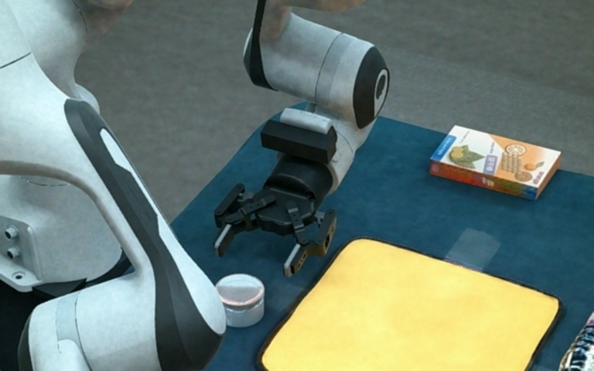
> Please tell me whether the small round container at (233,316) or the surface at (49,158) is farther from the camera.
small round container at (233,316)
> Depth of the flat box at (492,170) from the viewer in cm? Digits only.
231
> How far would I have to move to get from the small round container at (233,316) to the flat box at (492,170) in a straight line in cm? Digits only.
45
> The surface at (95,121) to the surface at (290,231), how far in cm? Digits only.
67
